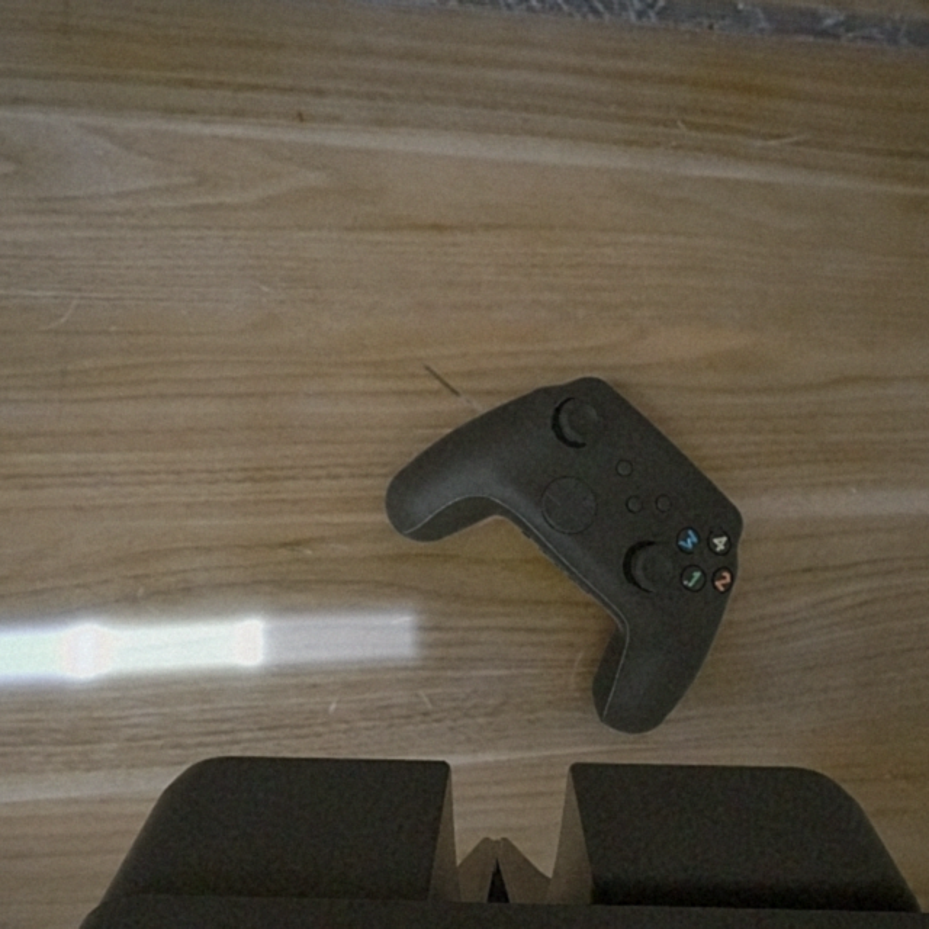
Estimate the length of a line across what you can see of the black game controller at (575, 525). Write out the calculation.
True size ≈ 13.9 cm
Opposite edges: (465, 422), (710, 650)
Size in the image = √((710 - 465)² + (650 - 422)²) = 335 px
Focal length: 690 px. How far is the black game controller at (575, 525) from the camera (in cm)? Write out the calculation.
Distance from the camera = focal length · true size / size in the image = 690 · 13.9 / 335 = 28.6 cm
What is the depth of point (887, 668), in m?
0.344
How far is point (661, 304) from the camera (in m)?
0.341
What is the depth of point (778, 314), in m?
0.353
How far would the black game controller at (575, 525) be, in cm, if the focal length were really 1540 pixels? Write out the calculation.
Distance from the camera = focal length · true size / size in the image = 1540 · 13.9 / 335 = 63.9 cm
